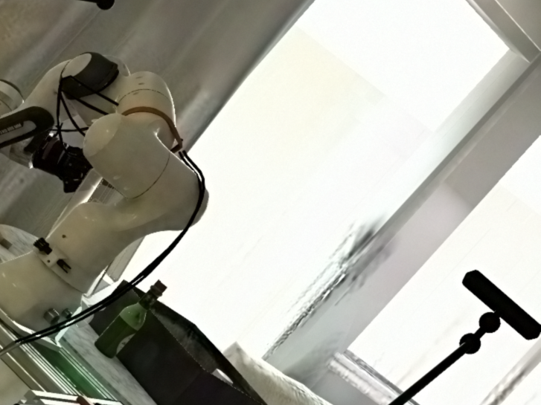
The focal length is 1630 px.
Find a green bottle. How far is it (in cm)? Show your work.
Pixel: (133, 321)
Opposite edges: (101, 352), (158, 288)
Span in pixels = √((158 − 101)² + (352 − 288)²) = 86 px
True span ≈ 16.8 cm
Depth = focal length × true span / span in pixels = 1630 × 16.8 / 86 = 318.4 cm
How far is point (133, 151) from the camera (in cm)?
273.3
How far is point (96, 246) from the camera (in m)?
2.778
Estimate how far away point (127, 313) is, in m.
3.148
